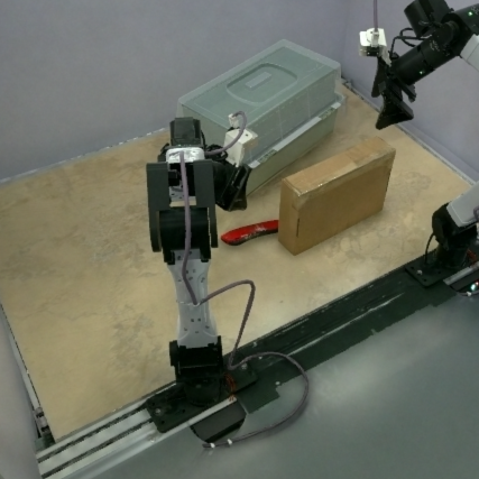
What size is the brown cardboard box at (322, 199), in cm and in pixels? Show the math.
Physical span ≈ 28.5 cm
Edges: (278, 222), (392, 165)
Span in the image = √((392 − 278)² + (222 − 165)²) = 127 px
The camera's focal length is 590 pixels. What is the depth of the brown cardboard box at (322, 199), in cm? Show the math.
Distance from the camera = focal length × physical span ÷ span in the image = 590 × 28.5 ÷ 127 = 132.4 cm
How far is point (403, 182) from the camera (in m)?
1.486
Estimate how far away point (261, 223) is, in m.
1.347
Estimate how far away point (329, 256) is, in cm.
130.9
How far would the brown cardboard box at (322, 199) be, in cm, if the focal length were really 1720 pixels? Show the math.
Distance from the camera = focal length × physical span ÷ span in the image = 1720 × 28.5 ÷ 127 = 386.0 cm
